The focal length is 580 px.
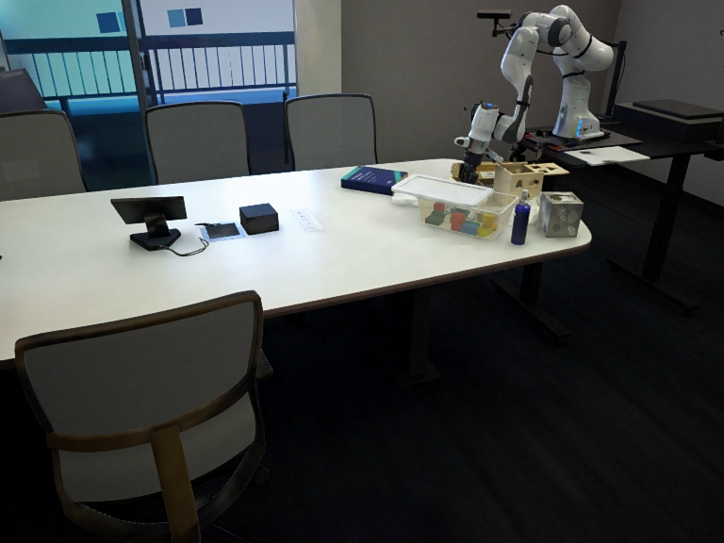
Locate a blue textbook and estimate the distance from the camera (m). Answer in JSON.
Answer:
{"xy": [357, 176], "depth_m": 2.488}

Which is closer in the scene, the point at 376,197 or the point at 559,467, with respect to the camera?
the point at 559,467

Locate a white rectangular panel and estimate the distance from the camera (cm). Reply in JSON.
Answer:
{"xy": [612, 156], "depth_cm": 239.3}

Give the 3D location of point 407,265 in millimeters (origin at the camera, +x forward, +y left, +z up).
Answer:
(1852, -147, 20)

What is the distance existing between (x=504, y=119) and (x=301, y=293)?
112.2 cm

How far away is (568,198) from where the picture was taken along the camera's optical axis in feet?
6.696

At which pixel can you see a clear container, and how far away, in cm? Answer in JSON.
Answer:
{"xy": [437, 215], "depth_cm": 208.8}

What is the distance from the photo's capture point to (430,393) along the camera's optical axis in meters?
2.444

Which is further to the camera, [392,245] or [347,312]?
[347,312]

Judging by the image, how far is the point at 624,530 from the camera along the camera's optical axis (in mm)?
1857

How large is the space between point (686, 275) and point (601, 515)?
202.2 centimetres

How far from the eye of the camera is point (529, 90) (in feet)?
7.176

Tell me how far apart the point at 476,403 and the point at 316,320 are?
94.5 centimetres

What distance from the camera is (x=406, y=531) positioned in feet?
6.062

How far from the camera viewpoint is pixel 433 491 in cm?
198.8

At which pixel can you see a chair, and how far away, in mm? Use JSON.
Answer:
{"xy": [137, 384], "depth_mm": 1181}

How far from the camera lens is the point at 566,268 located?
3473 mm

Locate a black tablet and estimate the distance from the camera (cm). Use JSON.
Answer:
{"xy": [167, 207], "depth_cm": 192.7}

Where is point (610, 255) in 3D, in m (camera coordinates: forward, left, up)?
(3.638, -1.565, 0.104)

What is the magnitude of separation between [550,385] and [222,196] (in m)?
1.612

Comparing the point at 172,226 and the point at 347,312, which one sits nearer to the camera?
the point at 172,226

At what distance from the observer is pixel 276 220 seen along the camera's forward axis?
81.18 inches
